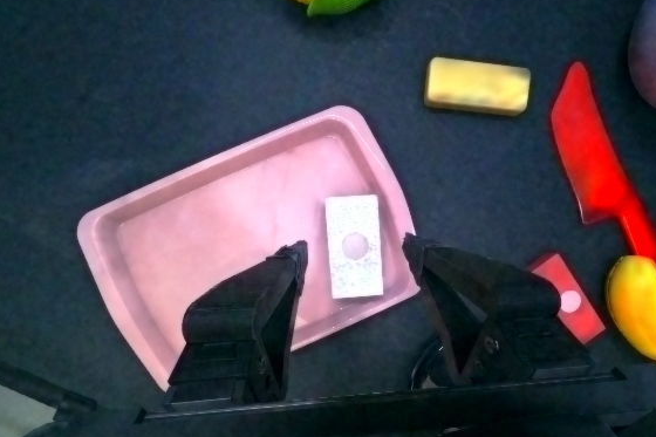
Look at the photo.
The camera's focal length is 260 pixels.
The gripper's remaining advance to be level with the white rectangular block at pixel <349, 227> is 2.9 cm.
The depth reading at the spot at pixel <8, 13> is 17.9 cm.
